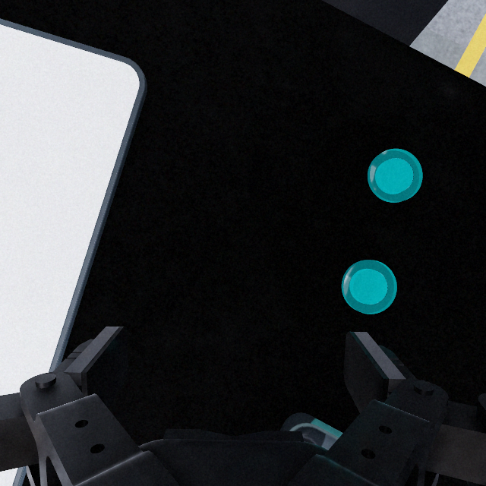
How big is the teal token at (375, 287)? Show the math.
Real size ≈ 2.9 cm
Edges: (341, 287), (397, 287)
Size in the image = 397 − 341 = 56 px
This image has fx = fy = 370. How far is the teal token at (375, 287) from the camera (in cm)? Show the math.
Distance from the camera = focal length × real size ÷ size in the image = 370 × 2.9 ÷ 56 = 19.2 cm
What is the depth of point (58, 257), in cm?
18.8
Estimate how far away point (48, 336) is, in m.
0.187
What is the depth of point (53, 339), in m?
0.187
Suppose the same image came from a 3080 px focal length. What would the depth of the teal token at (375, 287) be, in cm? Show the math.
Distance from the camera = focal length × real size ÷ size in the image = 3080 × 2.9 ÷ 56 = 159.5 cm
